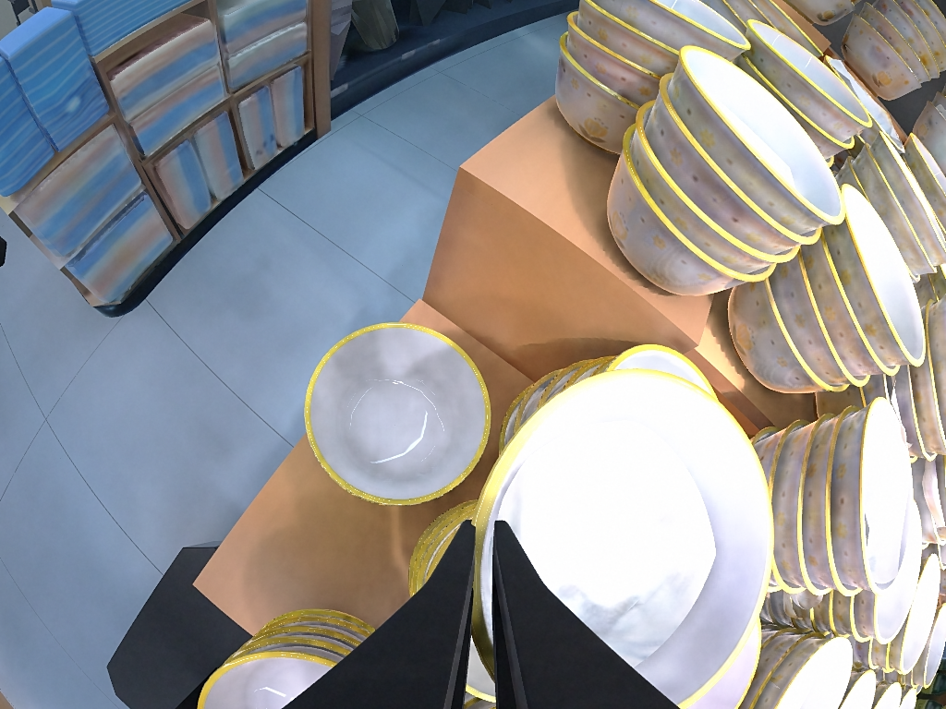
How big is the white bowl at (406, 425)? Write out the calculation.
Physical size ~ 12.0 cm
Edges: (304, 414), (490, 414)
Size in pixels = 490 - 304 = 186 px
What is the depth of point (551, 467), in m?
0.148
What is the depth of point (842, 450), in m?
0.151
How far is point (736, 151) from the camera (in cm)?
12.9
